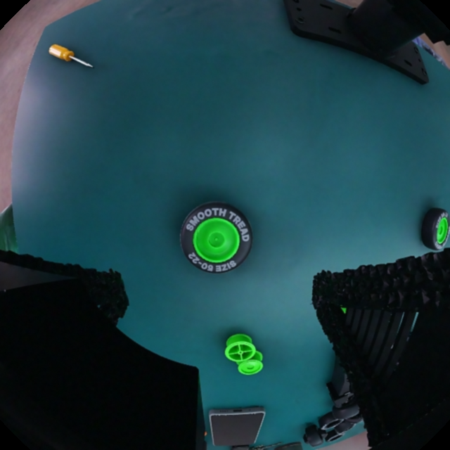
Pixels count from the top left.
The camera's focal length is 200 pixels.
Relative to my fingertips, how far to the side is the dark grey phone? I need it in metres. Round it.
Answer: right by 0.03 meters
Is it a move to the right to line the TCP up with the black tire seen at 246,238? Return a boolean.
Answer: true
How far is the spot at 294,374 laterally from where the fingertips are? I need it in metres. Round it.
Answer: right by 0.09 meters
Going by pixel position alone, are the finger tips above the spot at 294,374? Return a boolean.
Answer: true
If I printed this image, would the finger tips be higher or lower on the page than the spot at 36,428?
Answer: higher
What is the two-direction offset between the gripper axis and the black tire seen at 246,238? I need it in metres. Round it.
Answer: right by 0.02 meters, up by 0.02 meters
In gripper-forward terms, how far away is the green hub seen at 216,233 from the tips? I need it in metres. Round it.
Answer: 0.05 meters
